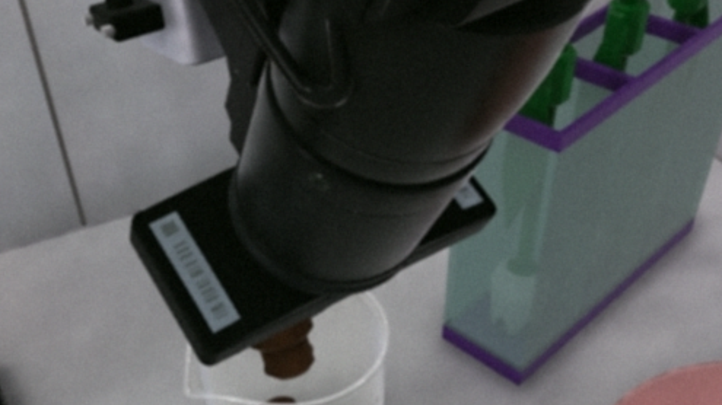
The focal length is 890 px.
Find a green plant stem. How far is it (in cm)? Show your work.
Pixel: (619, 28)
Edges: (605, 25), (643, 37)
Apparent span = √((643 − 605)² + (37 − 25)²) = 40 px
Actual span ≈ 1.9 cm
Depth = focal length × actual span / apparent span = 890 × 1.9 / 40 = 42.3 cm
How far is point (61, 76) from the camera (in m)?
0.51
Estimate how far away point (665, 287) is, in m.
0.50
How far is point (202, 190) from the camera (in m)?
0.26
